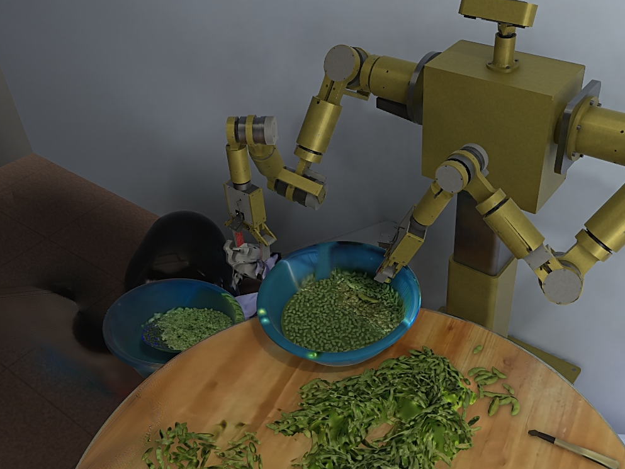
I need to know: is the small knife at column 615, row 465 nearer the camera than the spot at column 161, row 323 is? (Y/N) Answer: Y.
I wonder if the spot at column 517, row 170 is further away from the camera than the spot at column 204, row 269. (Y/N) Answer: N.
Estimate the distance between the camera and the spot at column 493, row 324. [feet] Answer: 5.9ft.
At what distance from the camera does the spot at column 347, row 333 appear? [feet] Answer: 5.3ft.
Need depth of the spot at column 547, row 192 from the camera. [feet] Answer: 5.0ft.
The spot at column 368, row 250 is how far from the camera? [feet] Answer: 5.7ft.
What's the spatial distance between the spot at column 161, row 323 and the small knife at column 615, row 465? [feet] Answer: 4.2ft.
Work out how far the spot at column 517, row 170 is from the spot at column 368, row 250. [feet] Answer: 1.5ft.
